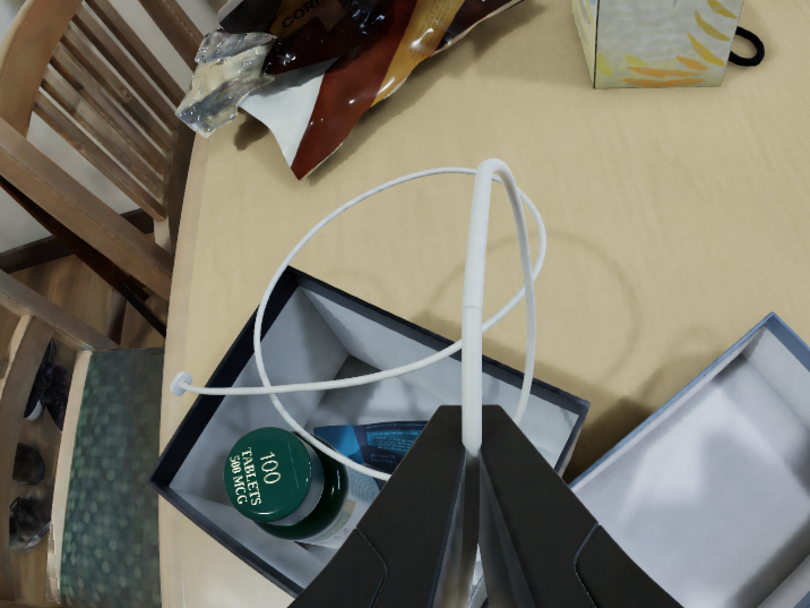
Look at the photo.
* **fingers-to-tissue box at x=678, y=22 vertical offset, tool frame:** up: 8.1 centimetres
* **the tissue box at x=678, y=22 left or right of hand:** right
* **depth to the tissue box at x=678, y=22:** 37.2 centimetres
